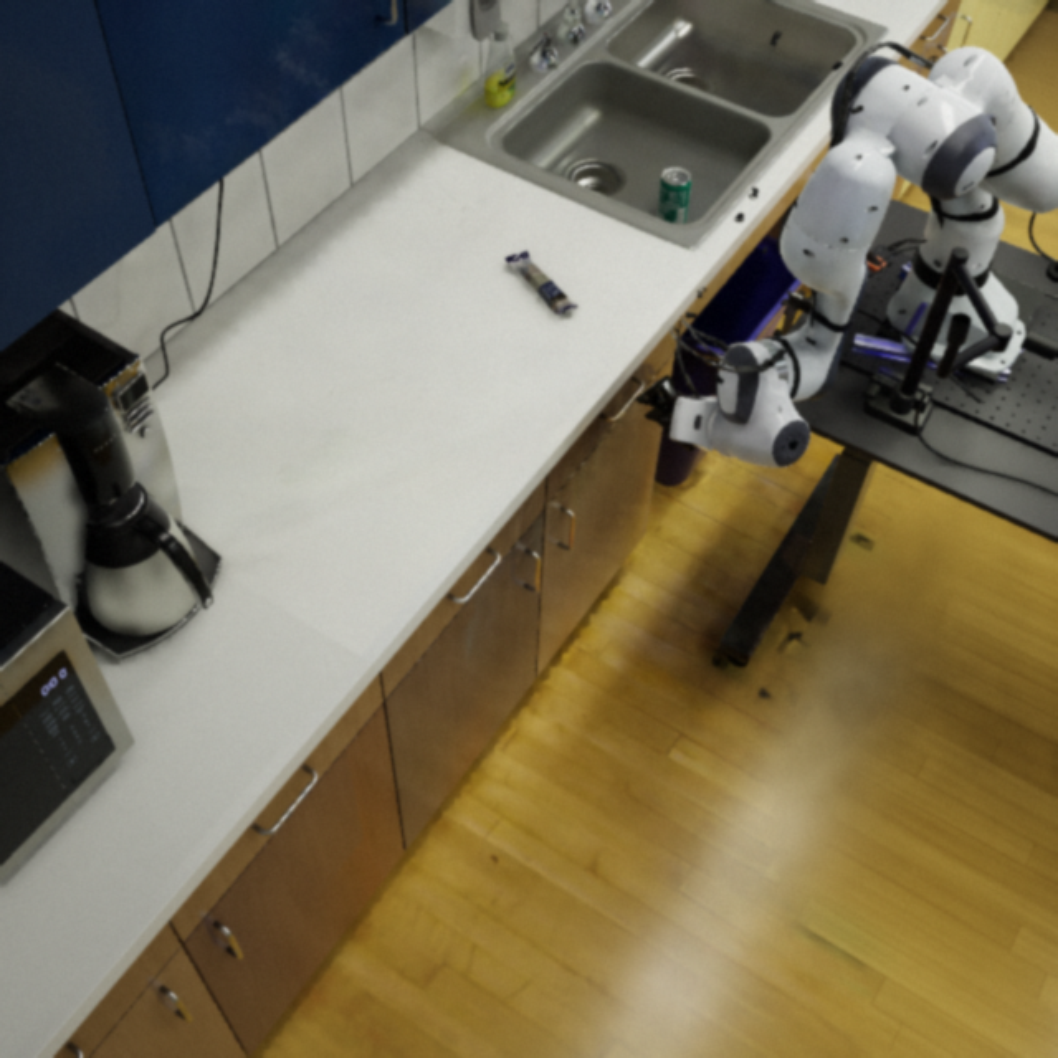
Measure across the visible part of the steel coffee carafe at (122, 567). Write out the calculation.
Physical size ≈ 13.5 cm
Opposite edges: (86, 585), (185, 538)
Apparent size = √((185 - 86)² + (585 - 538)²) = 110 px
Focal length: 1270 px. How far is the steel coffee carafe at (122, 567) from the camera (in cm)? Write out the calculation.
Depth = focal length · physical size / apparent size = 1270 · 13.5 / 110 = 155.9 cm
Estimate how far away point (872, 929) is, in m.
2.335
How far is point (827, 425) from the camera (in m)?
2.015
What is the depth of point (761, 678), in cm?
265.0
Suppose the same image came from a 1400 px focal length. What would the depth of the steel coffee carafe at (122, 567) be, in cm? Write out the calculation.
Depth = focal length · physical size / apparent size = 1400 · 13.5 / 110 = 171.8 cm
